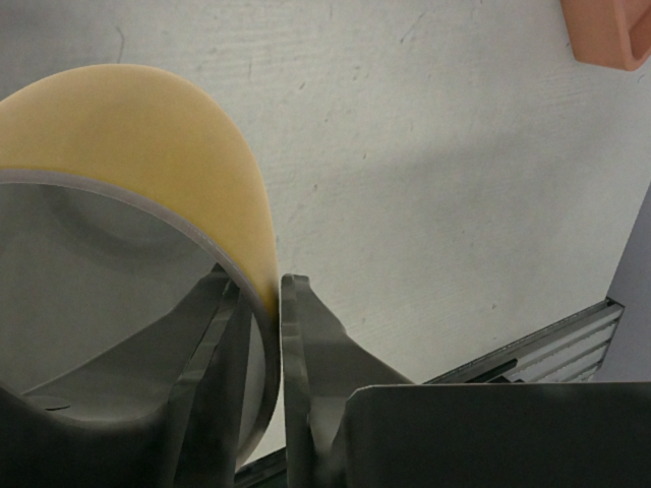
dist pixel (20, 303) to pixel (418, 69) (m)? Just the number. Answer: 0.303
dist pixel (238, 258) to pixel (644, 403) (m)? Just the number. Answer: 0.089
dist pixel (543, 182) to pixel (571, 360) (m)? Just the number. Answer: 0.304
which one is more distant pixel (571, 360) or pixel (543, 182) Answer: pixel (571, 360)
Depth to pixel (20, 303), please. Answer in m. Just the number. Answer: 0.188
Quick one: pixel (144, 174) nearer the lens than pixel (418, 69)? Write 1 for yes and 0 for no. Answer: 1
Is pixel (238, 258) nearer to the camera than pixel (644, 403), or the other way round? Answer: pixel (644, 403)
